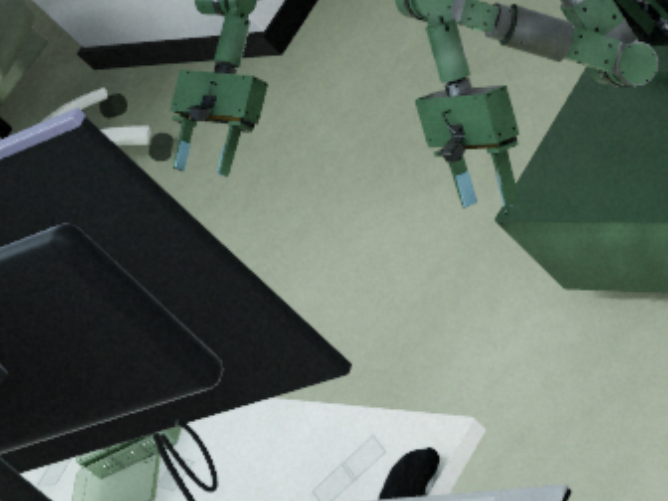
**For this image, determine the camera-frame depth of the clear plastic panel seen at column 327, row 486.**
The clear plastic panel seen at column 327, row 486 sits about 3.57 meters away.

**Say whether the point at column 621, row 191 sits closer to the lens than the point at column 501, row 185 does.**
nope

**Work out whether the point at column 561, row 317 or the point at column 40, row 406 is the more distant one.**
The point at column 561, row 317.

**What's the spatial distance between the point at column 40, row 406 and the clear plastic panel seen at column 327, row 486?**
My estimate is 0.84 meters.

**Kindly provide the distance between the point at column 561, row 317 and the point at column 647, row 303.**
My estimate is 0.20 meters.

